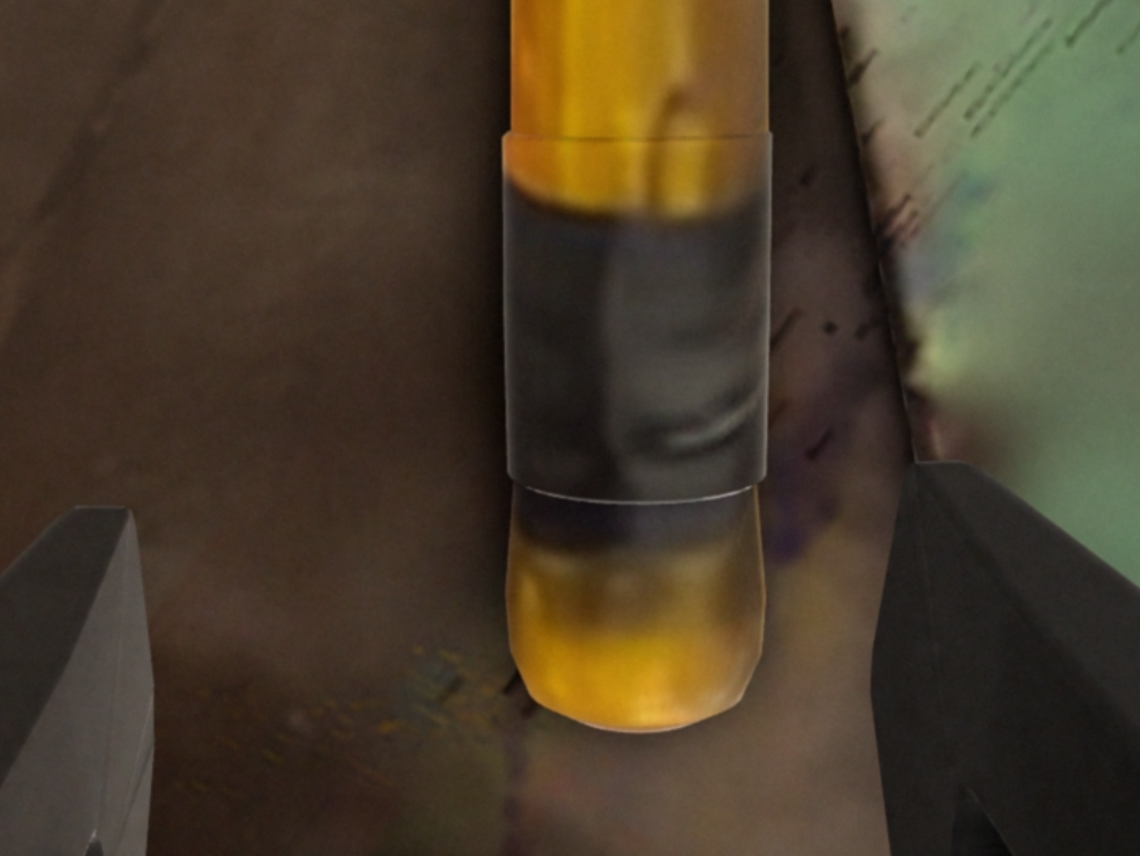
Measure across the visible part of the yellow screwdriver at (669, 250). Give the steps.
True span ≈ 1.8 cm
Opposite edges: (503, 250), (769, 250)
Apparent span = 769 - 503 = 266 px
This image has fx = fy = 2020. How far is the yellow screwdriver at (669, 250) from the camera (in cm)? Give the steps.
Distance = focal length * true span / apparent span = 2020 * 1.8 / 266 = 13.7 cm
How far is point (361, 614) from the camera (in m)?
0.15
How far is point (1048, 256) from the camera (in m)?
0.14
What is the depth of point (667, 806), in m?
0.15
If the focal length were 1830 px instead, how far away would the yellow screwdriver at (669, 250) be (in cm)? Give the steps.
Distance = focal length * true span / apparent span = 1830 * 1.8 / 266 = 12.4 cm
